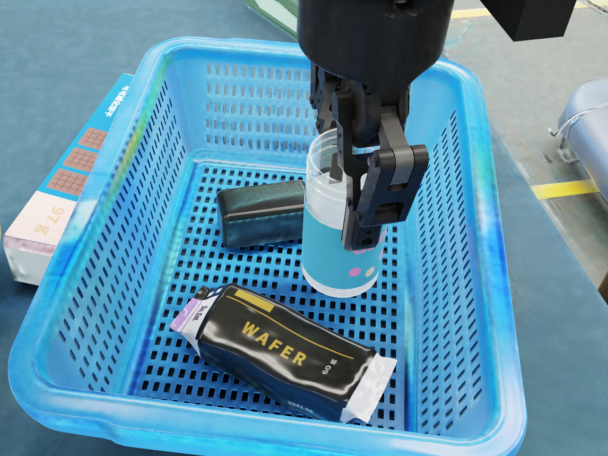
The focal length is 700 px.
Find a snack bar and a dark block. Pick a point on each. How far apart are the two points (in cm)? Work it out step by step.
Snack bar: at (319, 381), depth ≈ 41.9 cm
Dark block: at (250, 226), depth ≈ 52.4 cm
Offset in the image plane ≈ 10.3 cm
Depth offset = 52.4 − 41.9 = 10.5 cm
Total distance = √(offset in the image plane² + depth offset²) = √(10.3² + 10.5²) = 14.7 cm
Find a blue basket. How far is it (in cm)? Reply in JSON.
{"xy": [119, 411], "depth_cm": 33.6}
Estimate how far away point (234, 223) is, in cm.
51.8
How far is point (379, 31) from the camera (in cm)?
31.2
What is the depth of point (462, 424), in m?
0.375
